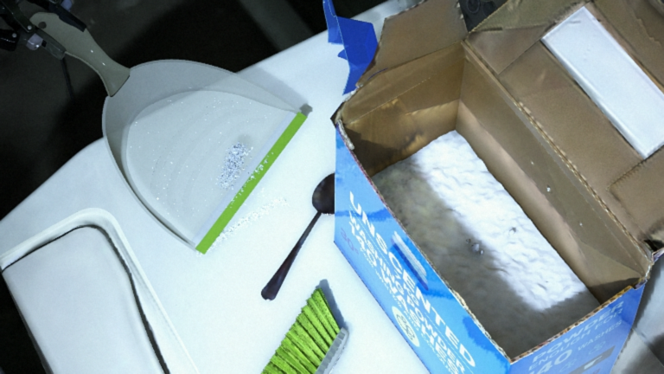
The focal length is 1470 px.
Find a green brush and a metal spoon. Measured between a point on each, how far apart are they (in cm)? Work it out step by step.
Green brush: pixel (316, 338), depth ≈ 153.7 cm
Metal spoon: pixel (322, 190), depth ≈ 165.5 cm
Gap in the image plane ≈ 15.5 cm
Depth gap = 165.5 - 153.7 = 11.8 cm
Total distance = √(gap in the image plane² + depth gap²) = √(15.5² + 11.8²) = 19.5 cm
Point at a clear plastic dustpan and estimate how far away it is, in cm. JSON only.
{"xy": [202, 173], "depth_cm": 162.8}
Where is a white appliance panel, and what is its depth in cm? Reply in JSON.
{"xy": [60, 315], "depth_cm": 164.9}
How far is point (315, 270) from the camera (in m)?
1.612
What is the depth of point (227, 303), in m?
1.594
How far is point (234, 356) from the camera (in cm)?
156.5
